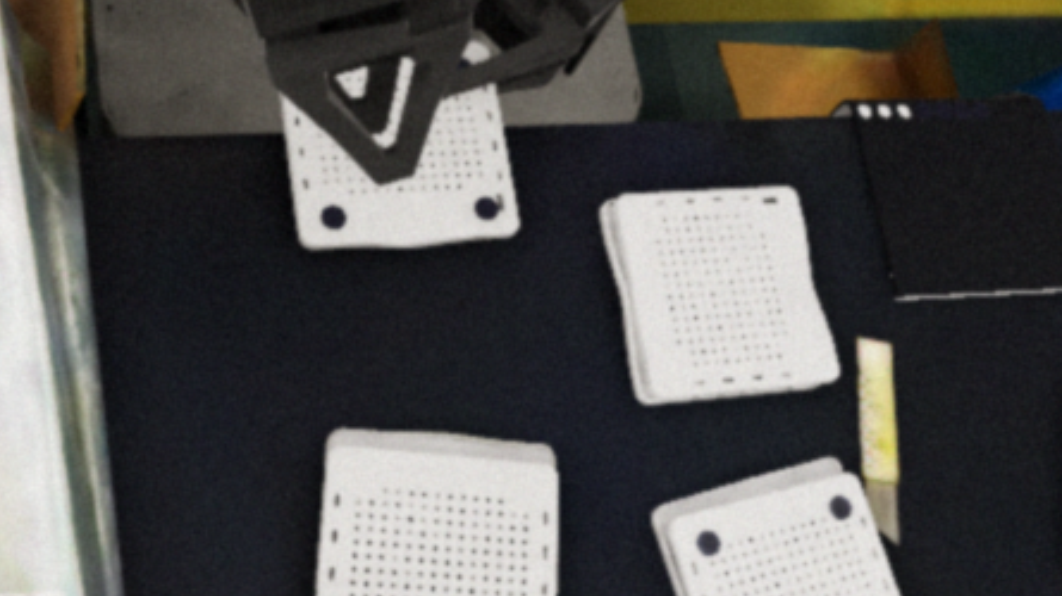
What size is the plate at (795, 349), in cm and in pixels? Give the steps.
Physical size ≈ 10.3 cm
Edges: (706, 191), (746, 390)
Size in pixels = √((746 − 706)² + (390 − 191)²) = 203 px
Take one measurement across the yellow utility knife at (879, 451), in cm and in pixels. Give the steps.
Physical size ≈ 9.9 cm
Edges: (873, 341), (884, 533)
Size in pixels = √((884 − 873)² + (533 − 341)²) = 192 px
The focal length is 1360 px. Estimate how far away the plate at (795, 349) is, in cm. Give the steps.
Depth = focal length × physical size / size in pixels = 1360 × 10.3 / 203 = 69.0 cm
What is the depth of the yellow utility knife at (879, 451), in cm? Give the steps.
Depth = focal length × physical size / size in pixels = 1360 × 9.9 / 192 = 70.1 cm
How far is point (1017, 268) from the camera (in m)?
0.74
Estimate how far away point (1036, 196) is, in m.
0.76
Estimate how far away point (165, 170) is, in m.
0.61
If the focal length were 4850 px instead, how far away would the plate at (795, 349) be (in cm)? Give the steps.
Depth = focal length × physical size / size in pixels = 4850 × 10.3 / 203 = 246.1 cm
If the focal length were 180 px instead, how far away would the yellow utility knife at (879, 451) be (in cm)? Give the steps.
Depth = focal length × physical size / size in pixels = 180 × 9.9 / 192 = 9.3 cm
